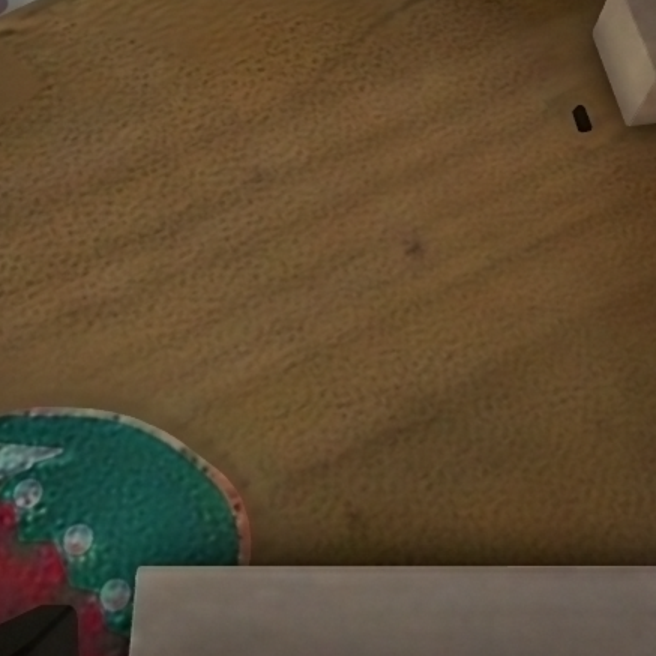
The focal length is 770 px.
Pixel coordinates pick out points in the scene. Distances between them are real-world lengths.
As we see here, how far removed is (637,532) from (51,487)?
0.090 metres

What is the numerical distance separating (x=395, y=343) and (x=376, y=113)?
0.159 feet

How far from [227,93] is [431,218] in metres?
0.048

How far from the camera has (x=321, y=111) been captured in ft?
0.489

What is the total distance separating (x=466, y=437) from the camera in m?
0.124

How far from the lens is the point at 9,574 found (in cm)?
11.4

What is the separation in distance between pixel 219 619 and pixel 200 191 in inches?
3.01

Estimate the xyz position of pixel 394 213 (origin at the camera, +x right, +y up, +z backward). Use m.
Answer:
(0.012, 0.021, -0.140)

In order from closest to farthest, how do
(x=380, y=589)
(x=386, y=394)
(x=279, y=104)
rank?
(x=380, y=589), (x=386, y=394), (x=279, y=104)

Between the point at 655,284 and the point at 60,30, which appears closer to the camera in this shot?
the point at 655,284

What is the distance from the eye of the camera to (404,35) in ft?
0.516

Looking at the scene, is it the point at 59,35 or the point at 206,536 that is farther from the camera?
the point at 59,35

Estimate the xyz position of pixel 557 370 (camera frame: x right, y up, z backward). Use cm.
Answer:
(3.8, -0.7, -12.9)

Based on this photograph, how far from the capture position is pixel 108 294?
0.133m

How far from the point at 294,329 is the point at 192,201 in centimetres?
3.2

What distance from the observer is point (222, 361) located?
12.8cm

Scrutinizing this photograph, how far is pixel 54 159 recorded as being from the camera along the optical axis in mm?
144

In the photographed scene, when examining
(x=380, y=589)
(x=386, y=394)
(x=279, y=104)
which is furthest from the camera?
(x=279, y=104)

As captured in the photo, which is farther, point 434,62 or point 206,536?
point 434,62

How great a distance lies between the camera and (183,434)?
0.404 ft

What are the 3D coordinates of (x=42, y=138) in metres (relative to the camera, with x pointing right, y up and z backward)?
(-0.055, 0.036, -0.146)

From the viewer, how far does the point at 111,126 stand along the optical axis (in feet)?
0.482
